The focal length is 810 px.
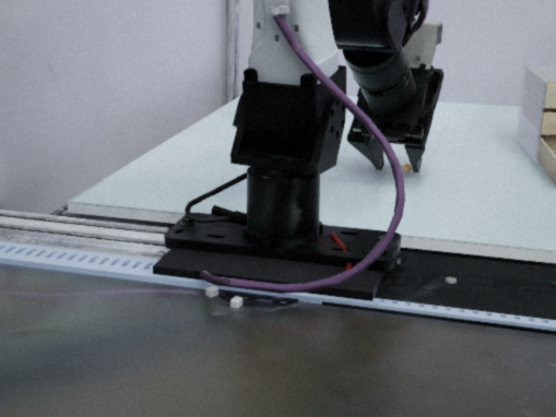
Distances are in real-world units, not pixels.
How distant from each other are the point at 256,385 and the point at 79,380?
11.2 cm

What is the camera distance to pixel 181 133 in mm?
1157

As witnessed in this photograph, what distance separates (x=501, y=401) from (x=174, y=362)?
0.685 ft

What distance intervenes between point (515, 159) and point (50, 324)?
0.677m

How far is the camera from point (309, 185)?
67.3 centimetres

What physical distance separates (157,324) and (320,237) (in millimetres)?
181

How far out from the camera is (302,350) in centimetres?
55.5

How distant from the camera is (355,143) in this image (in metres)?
0.939

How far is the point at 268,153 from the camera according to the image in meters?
0.691

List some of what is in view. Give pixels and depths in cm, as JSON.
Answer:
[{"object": "beige jewelry box", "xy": [531, 87], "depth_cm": 107.8}]

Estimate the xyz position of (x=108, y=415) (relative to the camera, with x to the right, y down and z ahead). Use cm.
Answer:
(-9.9, 12.1, 47.5)

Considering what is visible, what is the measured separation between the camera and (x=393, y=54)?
811mm

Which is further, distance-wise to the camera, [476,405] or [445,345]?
[445,345]

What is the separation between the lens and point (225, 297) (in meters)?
0.631

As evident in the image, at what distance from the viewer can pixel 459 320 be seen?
601mm

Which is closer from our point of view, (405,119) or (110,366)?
(110,366)

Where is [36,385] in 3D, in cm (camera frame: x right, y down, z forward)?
(-15.0, 11.1, 50.4)

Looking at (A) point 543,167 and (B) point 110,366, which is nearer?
(B) point 110,366
